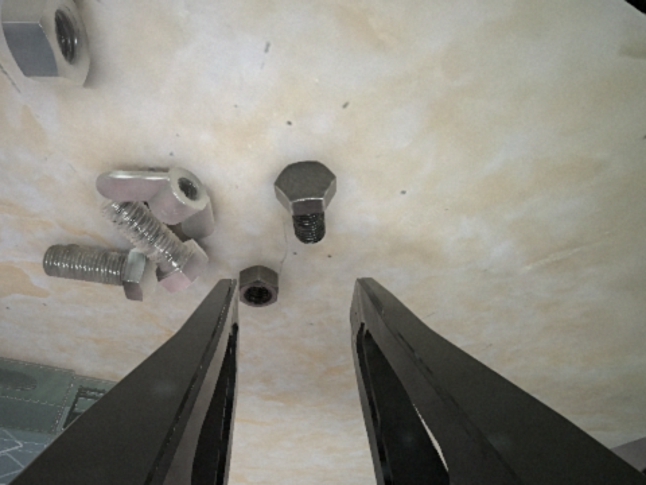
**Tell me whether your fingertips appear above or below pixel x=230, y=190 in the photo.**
The fingertips appear below pixel x=230, y=190 in the photo.

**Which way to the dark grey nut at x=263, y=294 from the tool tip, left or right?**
Easy: left.

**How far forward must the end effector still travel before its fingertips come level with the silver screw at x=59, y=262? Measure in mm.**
52 mm along the approach axis.

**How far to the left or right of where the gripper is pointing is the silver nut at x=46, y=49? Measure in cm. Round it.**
About 7 cm left, I think.

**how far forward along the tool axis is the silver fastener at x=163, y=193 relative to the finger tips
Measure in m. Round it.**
Approximately 0.04 m.

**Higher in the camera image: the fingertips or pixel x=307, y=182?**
In the camera image, pixel x=307, y=182 appears higher than the fingertips.

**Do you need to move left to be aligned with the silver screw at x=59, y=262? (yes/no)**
Yes

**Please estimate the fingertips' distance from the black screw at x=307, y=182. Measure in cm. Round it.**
The fingertips are 5 cm from the black screw at x=307, y=182.

